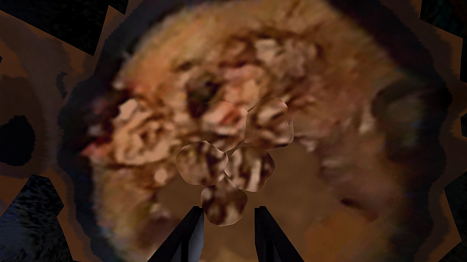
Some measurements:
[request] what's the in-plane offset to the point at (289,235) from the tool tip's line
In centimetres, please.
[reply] Right 3.9 cm; down 0.9 cm
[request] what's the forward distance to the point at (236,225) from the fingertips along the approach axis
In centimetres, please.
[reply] 0.6 cm
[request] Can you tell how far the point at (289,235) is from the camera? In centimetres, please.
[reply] 12.0 cm
